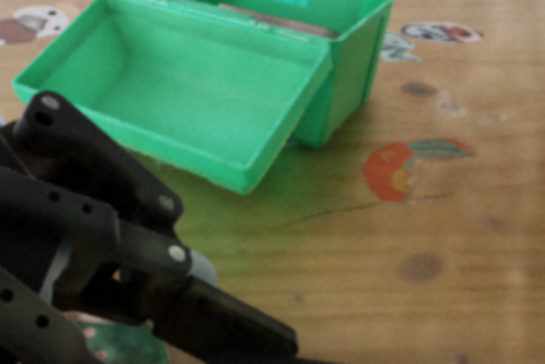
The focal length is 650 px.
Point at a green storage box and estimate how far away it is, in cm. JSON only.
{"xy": [153, 34], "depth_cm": 35.0}
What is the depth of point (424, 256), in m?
0.259
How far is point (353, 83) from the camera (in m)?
0.345
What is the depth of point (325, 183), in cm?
30.2
